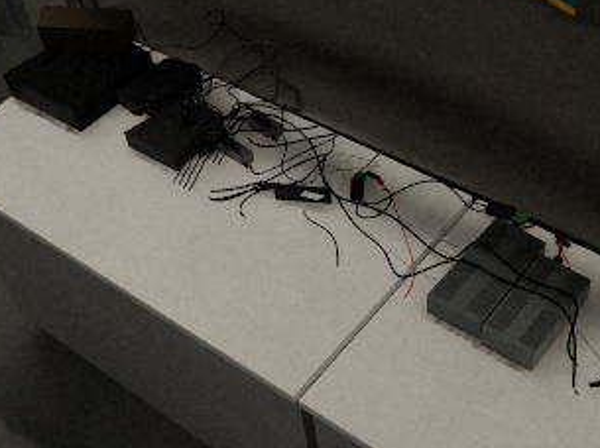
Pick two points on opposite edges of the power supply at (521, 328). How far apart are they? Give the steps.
Physical size ≈ 13.7 cm
Edge pixels: (501, 355), (545, 298)
Size in pixels = √((545 - 501)² + (355 - 298)²) = 72 px
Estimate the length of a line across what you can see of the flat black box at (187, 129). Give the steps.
Physical size ≈ 21.0 cm
Edge pixels: (143, 154), (220, 112)
Size in pixels = √((220 - 143)² + (154 - 112)²) = 88 px
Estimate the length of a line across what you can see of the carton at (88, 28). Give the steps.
Physical size ≈ 25.8 cm
Edge pixels: (35, 26), (137, 31)
Size in pixels = √((137 - 35)² + (31 - 26)²) = 102 px
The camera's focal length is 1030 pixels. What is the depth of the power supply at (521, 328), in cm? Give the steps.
Distance from the camera = focal length · physical size / size in pixels = 1030 · 13.7 / 72 = 196.0 cm
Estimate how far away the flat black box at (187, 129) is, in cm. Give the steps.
Distance from the camera = focal length · physical size / size in pixels = 1030 · 21.0 / 88 = 245.8 cm
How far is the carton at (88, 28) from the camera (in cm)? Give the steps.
Distance from the camera = focal length · physical size / size in pixels = 1030 · 25.8 / 102 = 260.5 cm
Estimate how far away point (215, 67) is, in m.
2.600
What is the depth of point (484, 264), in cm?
203.3
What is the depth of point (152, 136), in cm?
243.4
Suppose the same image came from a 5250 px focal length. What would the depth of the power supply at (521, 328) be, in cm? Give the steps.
Distance from the camera = focal length · physical size / size in pixels = 5250 · 13.7 / 72 = 999.0 cm
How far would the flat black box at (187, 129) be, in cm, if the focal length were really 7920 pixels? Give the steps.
Distance from the camera = focal length · physical size / size in pixels = 7920 · 21.0 / 88 = 1890.0 cm
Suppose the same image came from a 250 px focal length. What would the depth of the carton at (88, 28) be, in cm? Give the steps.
Distance from the camera = focal length · physical size / size in pixels = 250 · 25.8 / 102 = 63.2 cm
